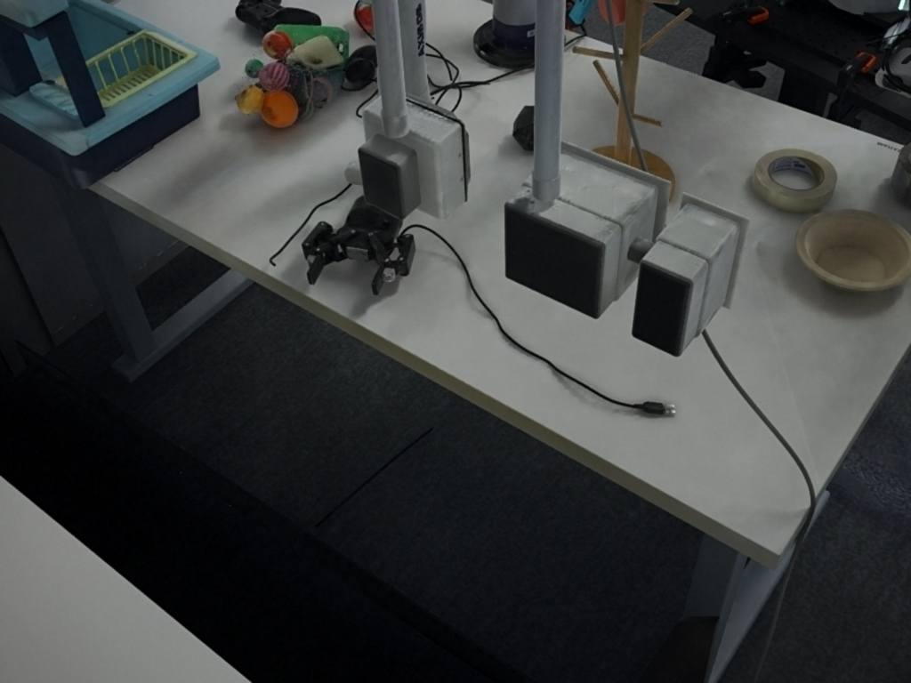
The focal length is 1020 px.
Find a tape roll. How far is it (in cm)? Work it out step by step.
Pixel: (773, 190)
Edge pixels: (754, 170), (834, 190)
Size in the image = √((834 - 754)² + (190 - 170)²) = 82 px
Actual size ≈ 11.5 cm
Depth = focal length × actual size / size in the image = 1020 × 11.5 / 82 = 143.0 cm
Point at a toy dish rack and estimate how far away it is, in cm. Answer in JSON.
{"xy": [118, 99], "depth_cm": 155.7}
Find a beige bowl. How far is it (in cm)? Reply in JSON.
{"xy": [841, 253], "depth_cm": 140.6}
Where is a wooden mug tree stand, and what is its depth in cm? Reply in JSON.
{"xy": [633, 7], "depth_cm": 130.7}
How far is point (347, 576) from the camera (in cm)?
189.6
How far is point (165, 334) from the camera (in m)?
2.344
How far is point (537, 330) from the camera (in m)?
1.338
